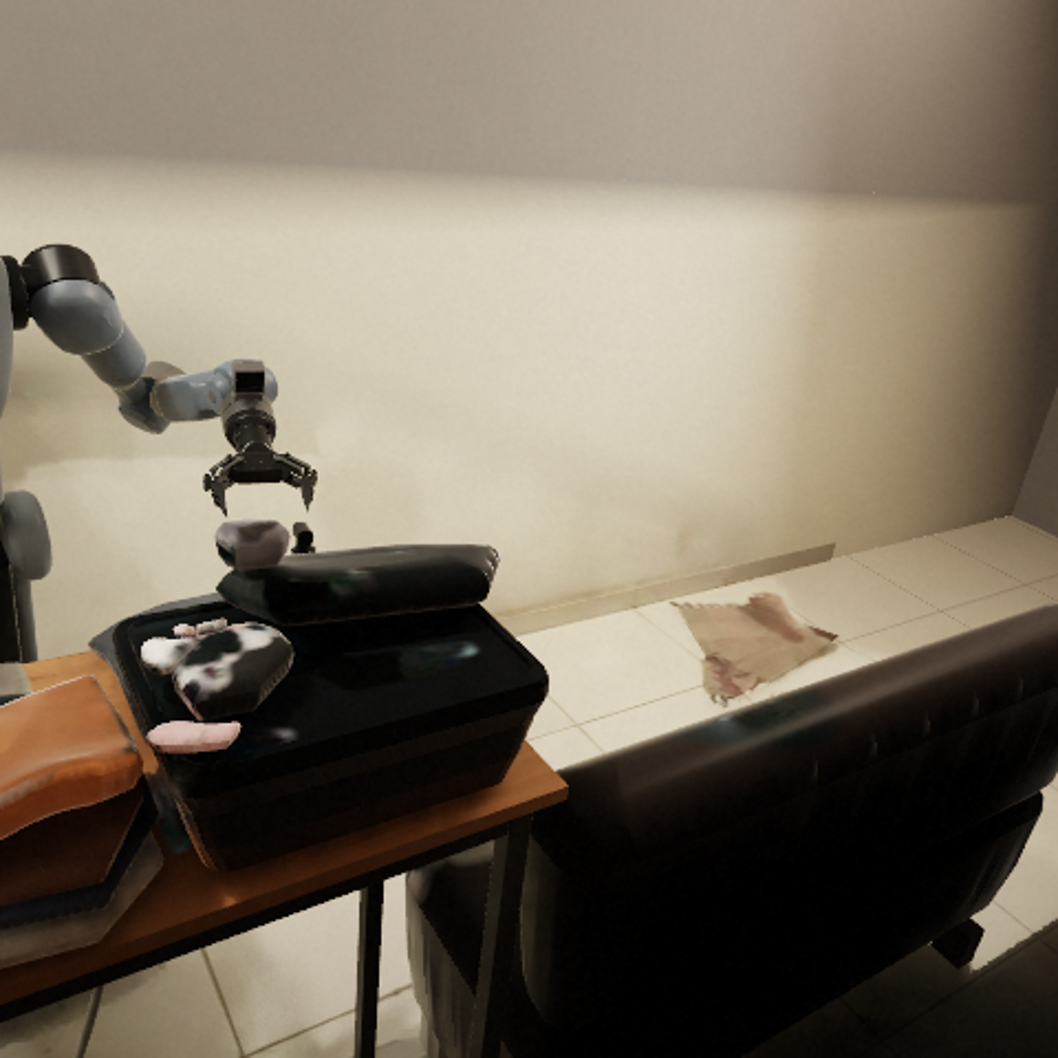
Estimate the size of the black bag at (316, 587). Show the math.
True size ≈ 27.6 cm
Opposite edges: (220, 597), (495, 570)
Apparent size = √((495 - 220)² + (597 - 570)²) = 276 px
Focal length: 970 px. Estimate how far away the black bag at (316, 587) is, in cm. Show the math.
Distance from the camera = focal length · true size / apparent size = 970 · 27.6 / 276 = 97.0 cm
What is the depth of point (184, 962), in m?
1.83
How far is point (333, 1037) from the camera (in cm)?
172.5
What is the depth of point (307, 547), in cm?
111.9
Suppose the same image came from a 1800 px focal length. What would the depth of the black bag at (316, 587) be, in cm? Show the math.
Distance from the camera = focal length · true size / apparent size = 1800 · 27.6 / 276 = 180.0 cm
